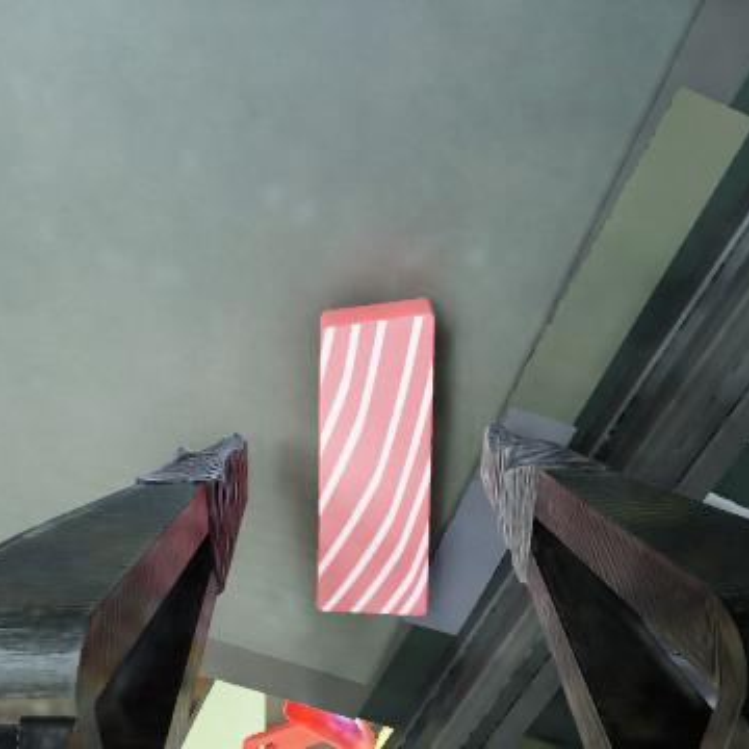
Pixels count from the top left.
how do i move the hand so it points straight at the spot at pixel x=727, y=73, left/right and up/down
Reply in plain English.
In the wrist camera view, aligning the jaws with the spot at pixel x=727, y=73 takes a move of 6.6cm right and 6.9cm up.
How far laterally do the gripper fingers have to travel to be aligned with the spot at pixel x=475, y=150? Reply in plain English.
The arm's lateral step to align the jaws with the spot at pixel x=475, y=150 is 2.1cm right.
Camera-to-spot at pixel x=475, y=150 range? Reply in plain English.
The depth at the spot at pixel x=475, y=150 is 13.4cm.
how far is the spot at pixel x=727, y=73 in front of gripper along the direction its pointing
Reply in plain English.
Ignoring sideways offset, the spot at pixel x=727, y=73 is ahead of the fingertips along the gripper's axis by 2.0cm.
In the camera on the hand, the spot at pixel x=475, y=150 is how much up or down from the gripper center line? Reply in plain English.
In the end effector frame, the vertical misalignment between the approach axis and the spot at pixel x=475, y=150 is 5.5cm up.
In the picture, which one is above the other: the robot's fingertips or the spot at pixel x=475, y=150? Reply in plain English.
In the picture, the spot at pixel x=475, y=150 is above the robot's fingertips.
